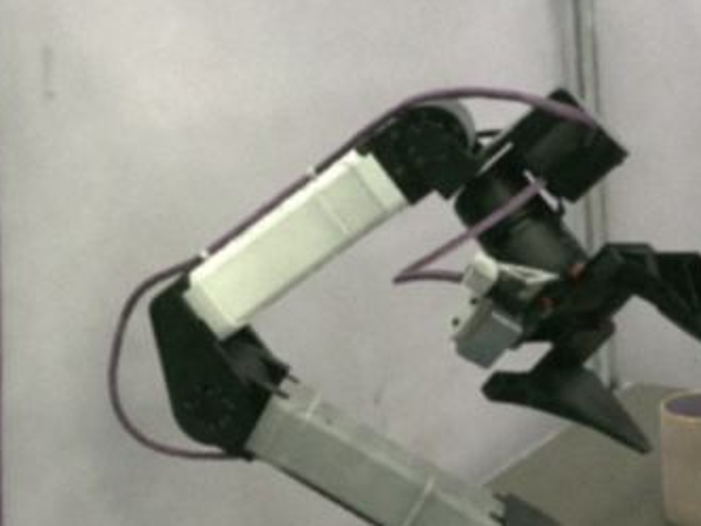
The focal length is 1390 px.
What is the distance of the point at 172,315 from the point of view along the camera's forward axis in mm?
1024

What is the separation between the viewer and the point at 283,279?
102.5 centimetres

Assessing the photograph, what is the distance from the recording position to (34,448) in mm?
1109

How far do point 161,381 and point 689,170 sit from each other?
81.8 centimetres

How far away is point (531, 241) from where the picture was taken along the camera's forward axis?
967mm

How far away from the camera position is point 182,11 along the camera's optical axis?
1236 mm

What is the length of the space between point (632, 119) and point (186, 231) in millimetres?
748

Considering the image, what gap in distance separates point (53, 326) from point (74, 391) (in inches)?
2.40

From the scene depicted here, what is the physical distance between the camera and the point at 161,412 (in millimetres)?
1228

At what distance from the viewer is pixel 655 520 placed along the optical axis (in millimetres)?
1410

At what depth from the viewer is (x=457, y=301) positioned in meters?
1.620

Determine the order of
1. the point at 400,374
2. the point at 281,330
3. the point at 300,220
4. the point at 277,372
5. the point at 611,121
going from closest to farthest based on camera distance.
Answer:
1. the point at 300,220
2. the point at 277,372
3. the point at 281,330
4. the point at 400,374
5. the point at 611,121

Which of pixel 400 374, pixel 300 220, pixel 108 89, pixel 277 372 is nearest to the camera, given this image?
pixel 300 220

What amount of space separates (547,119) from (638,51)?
827 mm

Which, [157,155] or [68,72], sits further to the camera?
[157,155]

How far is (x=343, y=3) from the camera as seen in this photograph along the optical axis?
1.435 m

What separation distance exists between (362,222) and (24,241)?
11.12 inches

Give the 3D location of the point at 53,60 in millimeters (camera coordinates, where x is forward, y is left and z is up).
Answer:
(1112, 241, 165)

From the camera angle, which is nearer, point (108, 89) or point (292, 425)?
point (292, 425)

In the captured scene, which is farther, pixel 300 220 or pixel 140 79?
pixel 140 79

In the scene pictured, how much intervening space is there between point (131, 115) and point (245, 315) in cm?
25.3

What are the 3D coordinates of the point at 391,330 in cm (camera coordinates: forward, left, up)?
(151.5, -4.4, -7.3)

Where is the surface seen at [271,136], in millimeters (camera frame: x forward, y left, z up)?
(1343, 77, 123)
